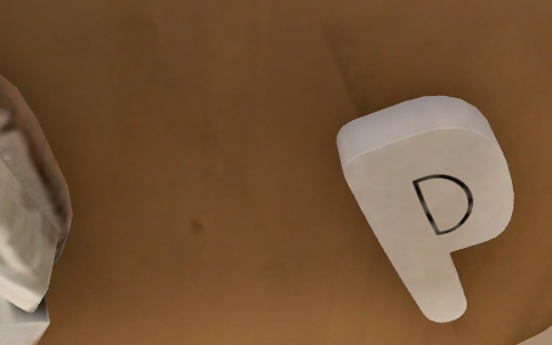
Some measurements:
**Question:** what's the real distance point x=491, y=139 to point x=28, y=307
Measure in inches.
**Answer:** 3.5 inches

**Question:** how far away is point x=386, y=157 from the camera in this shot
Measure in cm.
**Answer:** 12.1 centimeters

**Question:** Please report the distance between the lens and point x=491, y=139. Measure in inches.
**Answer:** 4.8 inches

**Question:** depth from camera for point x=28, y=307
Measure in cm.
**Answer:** 12.8 centimeters

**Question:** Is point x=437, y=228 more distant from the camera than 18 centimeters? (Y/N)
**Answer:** N

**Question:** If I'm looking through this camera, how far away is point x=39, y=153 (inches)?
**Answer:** 4.8 inches

